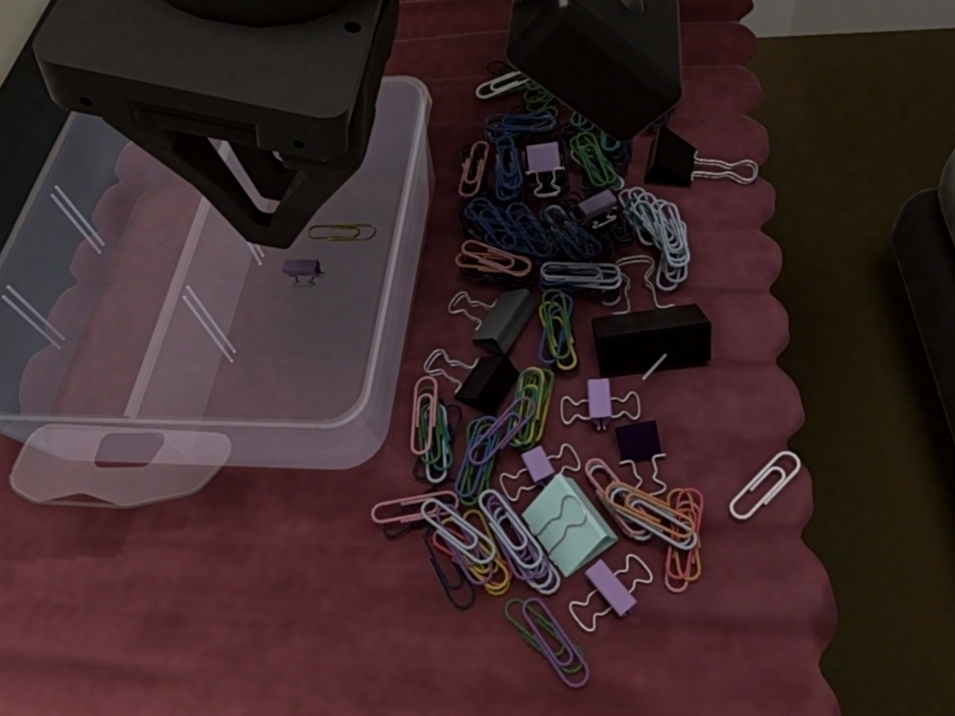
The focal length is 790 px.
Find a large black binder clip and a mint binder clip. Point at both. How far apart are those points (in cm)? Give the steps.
Large black binder clip: pixel (644, 334), depth: about 26.7 cm
Mint binder clip: pixel (584, 537), depth: about 24.2 cm
Gap in the image plane: about 6.7 cm
Depth gap = 26.7 - 24.2 = 2.5 cm
Distance = sqrt(gap in the image plane^2 + depth gap^2) = sqrt(6.7^2 + 2.5^2) = 7.2 cm
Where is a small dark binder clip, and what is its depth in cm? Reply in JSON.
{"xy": [638, 440], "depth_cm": 26.0}
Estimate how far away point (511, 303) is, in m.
0.289
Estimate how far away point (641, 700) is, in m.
0.227
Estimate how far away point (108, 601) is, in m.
0.264
